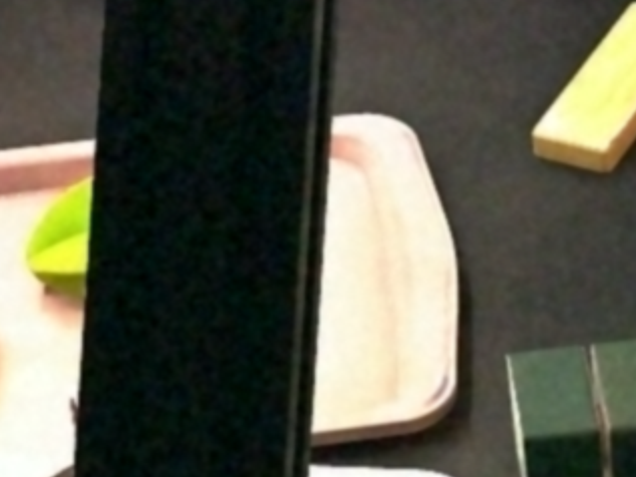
<question>Give me the depth of the point at 392,361. Use millimetres. Reply in plain English.</question>
<answer>I'd estimate 1058 mm.</answer>
<question>Find the depth of the point at 29,45. Use millimetres. Reply in plain English.</question>
<answer>It's roughly 1204 mm from the lens.</answer>
<question>From the camera, how far is the point at 600,387 (millimetres)? Reply in plain English.</question>
<answer>Roughly 987 mm.</answer>
<question>Estimate how far from the lens the point at 47,85 is. Use millimetres. Reply in plain English.</question>
<answer>Its depth is about 1185 mm.</answer>
